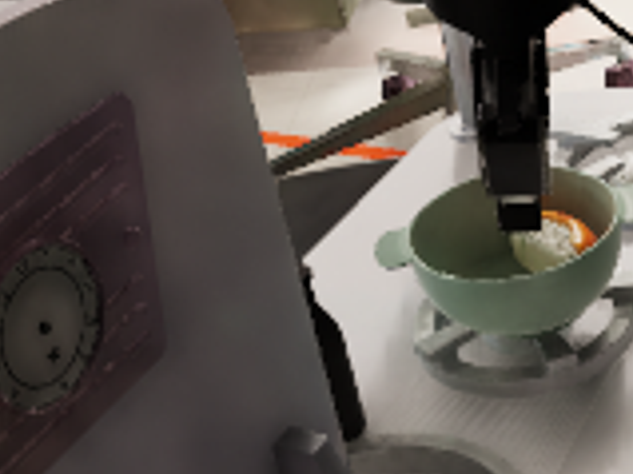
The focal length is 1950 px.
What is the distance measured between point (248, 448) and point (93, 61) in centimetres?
16.9

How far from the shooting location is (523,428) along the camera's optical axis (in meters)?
1.05

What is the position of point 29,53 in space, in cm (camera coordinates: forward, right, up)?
(58.6, -8.6, 5.5)

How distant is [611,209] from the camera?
3.565 feet

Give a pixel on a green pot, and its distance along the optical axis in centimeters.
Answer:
[467,248], 113.2 centimeters

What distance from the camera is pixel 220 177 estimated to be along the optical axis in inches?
26.46

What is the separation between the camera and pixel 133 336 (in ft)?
2.10

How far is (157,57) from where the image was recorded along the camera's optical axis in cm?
63.5

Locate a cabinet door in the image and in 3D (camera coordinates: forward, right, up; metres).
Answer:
[109, 340], at (0.628, -0.067, -0.033)

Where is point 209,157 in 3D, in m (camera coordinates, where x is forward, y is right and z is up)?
(0.665, -0.037, 0.027)

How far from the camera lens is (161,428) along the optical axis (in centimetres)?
66.3

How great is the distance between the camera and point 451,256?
112.6 cm

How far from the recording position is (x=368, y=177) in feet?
5.01

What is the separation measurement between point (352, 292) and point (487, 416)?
0.541 feet
